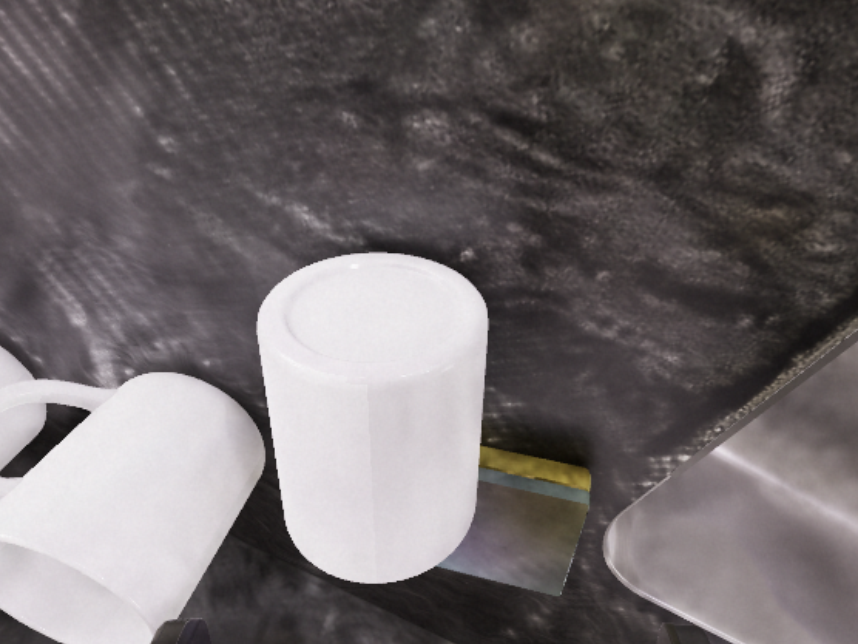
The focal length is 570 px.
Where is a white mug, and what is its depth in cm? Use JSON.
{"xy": [394, 462], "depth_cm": 15.5}
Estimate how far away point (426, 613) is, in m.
0.331
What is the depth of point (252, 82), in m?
0.172
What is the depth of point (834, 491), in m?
0.386
